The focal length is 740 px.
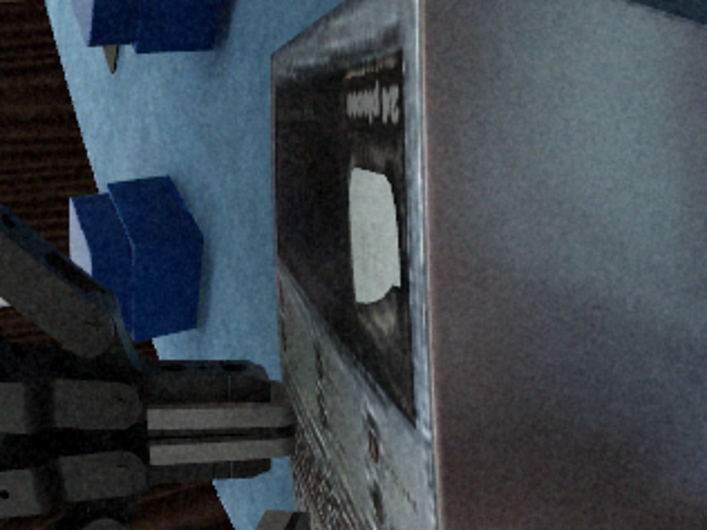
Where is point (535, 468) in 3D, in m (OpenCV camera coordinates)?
(0.021, 0.024, 0.083)

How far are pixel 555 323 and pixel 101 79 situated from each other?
534 millimetres

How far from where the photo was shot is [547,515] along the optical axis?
8.5 cm

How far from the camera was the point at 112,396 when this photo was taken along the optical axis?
0.549 ft

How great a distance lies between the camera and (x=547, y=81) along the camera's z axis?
7.5cm

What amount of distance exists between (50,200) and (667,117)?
1044mm

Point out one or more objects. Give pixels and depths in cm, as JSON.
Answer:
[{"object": "white cardboard box", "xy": [558, 276], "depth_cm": 8.0}]

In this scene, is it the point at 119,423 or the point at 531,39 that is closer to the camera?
the point at 531,39

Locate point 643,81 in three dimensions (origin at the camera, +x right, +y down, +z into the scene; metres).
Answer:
(0.032, -0.022, 0.078)

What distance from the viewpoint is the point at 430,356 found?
3.06 inches

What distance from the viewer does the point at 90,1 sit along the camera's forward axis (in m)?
0.288

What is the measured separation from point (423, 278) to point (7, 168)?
1040mm

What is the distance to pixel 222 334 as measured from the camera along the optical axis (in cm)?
36.7

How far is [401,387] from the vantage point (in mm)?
88

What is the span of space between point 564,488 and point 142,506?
0.732 metres

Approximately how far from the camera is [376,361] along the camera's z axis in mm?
98
